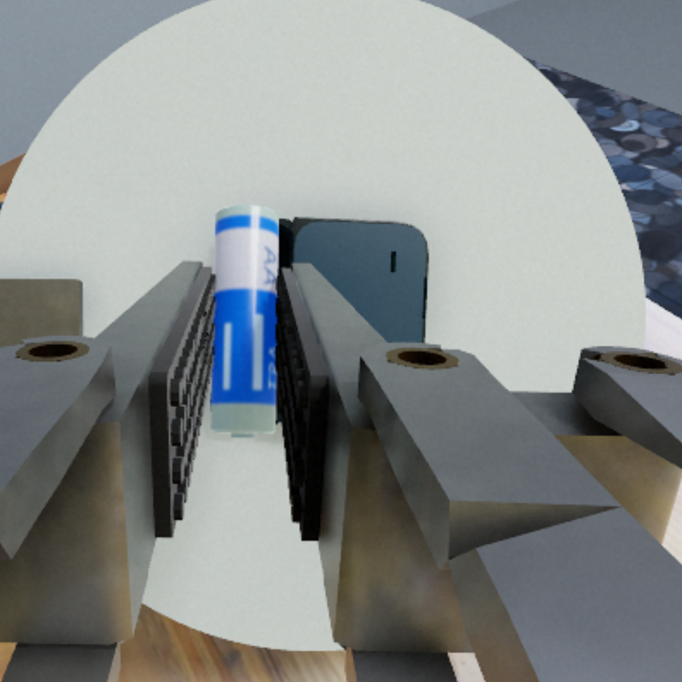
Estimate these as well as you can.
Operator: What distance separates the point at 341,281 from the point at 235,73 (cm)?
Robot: 7.2
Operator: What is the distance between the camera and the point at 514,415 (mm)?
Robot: 42
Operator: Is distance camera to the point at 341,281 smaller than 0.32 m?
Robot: Yes.
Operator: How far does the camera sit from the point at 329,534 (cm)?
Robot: 6.0
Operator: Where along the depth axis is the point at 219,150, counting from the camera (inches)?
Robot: 7.4
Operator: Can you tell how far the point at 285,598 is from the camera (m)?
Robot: 0.185
